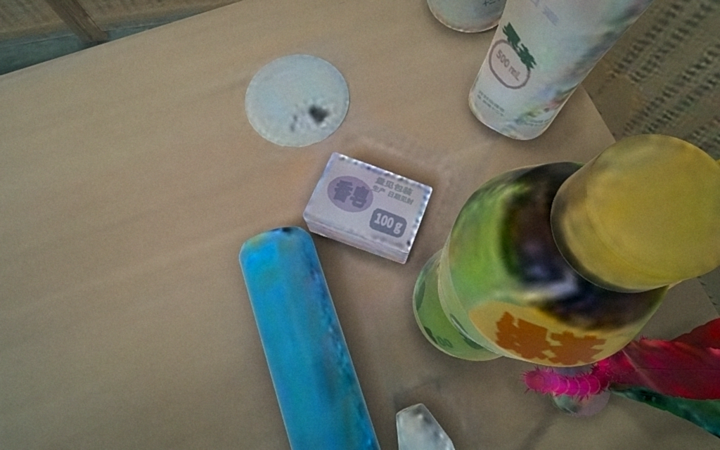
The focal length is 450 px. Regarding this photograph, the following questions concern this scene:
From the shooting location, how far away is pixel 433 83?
330mm

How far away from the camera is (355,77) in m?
0.333

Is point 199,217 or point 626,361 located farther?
point 199,217

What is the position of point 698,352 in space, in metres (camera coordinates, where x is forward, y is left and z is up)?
(0.159, -0.121, -0.045)

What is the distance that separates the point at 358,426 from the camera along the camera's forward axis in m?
0.231

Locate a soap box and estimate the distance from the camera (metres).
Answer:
(347,212), 0.266 metres

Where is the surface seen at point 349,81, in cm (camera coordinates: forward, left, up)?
(33.2, 0.8, 10.6)

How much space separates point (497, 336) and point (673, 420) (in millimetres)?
207

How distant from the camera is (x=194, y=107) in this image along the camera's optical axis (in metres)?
0.328

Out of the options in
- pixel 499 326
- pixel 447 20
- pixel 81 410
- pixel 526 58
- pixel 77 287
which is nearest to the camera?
pixel 499 326

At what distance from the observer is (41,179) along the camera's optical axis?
0.313 metres

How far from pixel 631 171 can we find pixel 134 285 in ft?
0.944

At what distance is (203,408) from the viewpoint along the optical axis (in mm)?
269

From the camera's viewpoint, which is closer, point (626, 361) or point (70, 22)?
point (626, 361)

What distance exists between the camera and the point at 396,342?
279mm

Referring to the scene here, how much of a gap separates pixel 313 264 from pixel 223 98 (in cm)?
15.4

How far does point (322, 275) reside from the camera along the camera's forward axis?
0.861ft

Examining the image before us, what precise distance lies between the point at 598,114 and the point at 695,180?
25.8 cm
